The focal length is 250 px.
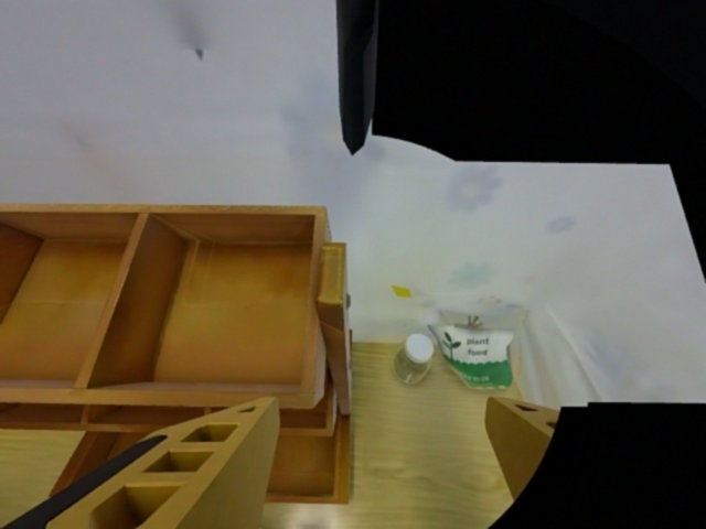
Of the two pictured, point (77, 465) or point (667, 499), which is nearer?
point (667, 499)

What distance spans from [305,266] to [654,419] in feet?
0.66

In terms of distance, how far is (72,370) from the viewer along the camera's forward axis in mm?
178

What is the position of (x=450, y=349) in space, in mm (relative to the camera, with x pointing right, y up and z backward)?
(151, -132, -380)

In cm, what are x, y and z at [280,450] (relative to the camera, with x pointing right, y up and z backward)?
(-11.8, -30.5, -40.3)

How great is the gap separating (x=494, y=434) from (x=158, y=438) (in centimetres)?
10.2

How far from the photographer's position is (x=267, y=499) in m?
0.34

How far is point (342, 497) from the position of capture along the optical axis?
337mm

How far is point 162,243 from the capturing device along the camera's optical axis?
187mm

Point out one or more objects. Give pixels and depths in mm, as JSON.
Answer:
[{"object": "clear bottle", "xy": [408, 368], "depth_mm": 420}]

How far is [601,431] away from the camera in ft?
0.04

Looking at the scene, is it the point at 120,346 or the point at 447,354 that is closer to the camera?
the point at 120,346

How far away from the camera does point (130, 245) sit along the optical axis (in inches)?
6.51

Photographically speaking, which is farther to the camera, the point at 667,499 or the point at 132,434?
the point at 132,434

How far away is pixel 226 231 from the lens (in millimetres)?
199

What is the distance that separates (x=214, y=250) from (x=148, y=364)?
0.309 ft

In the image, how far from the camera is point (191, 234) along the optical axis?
20.3cm

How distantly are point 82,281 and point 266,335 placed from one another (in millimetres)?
163
